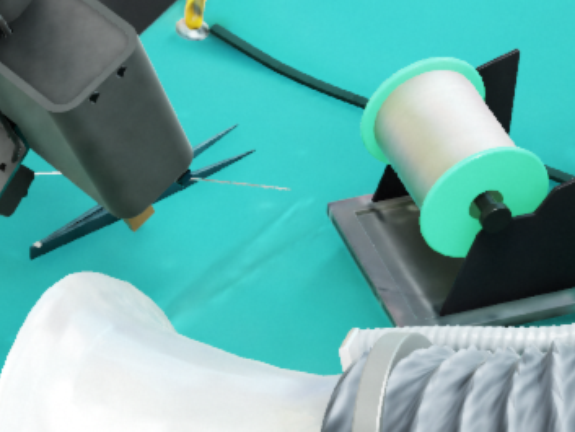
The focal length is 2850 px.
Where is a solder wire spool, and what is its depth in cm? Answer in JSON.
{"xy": [437, 100], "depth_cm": 123.1}
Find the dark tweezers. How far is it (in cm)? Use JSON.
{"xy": [72, 233], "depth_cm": 128.2}
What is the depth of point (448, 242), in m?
1.219
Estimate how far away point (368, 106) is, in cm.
124.8
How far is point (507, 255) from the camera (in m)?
1.227
